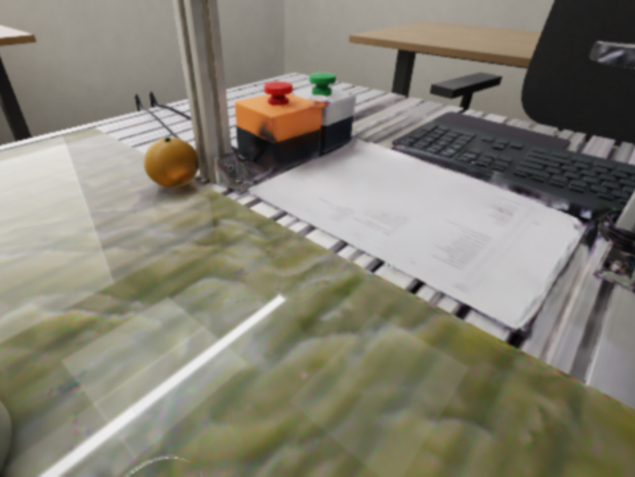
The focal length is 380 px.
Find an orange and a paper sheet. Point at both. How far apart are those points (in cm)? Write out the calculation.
Orange: at (163, 160), depth ≈ 41.6 cm
Paper sheet: at (433, 206), depth ≈ 41.7 cm
Difference in the image plane ≈ 29.6 cm
Depth difference = 41.7 - 41.6 = 0.1 cm
Distance = √(difference in the image plane² + depth difference²) = √(29.6² + 0.1²) = 29.6 cm
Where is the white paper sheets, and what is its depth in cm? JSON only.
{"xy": [545, 293], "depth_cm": 31.1}
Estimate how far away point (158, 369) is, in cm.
25.2
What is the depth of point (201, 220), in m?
0.40
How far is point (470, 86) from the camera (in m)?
1.09
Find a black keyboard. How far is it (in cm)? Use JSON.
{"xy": [588, 195], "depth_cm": 41.5}
